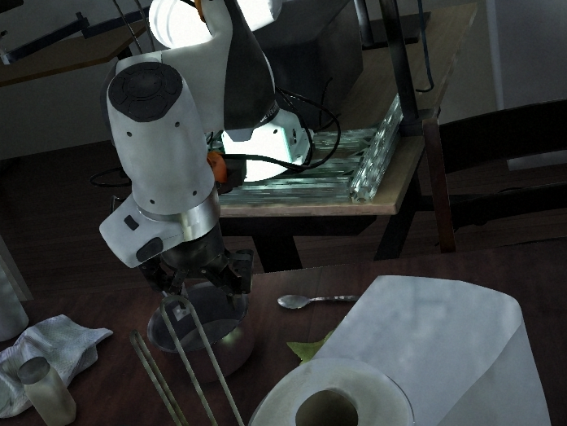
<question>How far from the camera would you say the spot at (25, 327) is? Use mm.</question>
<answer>1148 mm</answer>
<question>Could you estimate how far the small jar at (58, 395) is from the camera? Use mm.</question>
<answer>871 mm</answer>
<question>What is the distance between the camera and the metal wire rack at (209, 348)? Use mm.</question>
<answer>631 mm</answer>
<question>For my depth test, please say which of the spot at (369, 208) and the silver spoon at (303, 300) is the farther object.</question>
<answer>The spot at (369, 208)</answer>
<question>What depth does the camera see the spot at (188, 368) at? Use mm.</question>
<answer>651 mm</answer>
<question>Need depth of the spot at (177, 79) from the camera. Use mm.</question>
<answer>575 mm</answer>
